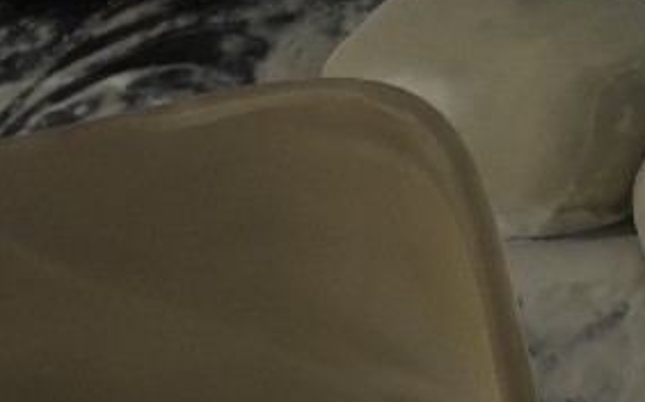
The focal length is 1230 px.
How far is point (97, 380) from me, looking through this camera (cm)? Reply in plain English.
The camera sees point (97, 380) at a depth of 33.3 cm.

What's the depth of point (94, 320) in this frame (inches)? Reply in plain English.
Seen from the camera, point (94, 320) lies at a depth of 12.5 in.

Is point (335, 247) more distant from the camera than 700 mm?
No.

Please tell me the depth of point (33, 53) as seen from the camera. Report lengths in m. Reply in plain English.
The distance from the camera to point (33, 53) is 0.762 m.

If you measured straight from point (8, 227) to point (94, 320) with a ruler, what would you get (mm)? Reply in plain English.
As the crow flies, point (8, 227) to point (94, 320) is 37 mm.

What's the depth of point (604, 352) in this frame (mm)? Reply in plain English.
The distance between the lens and point (604, 352) is 518 mm.

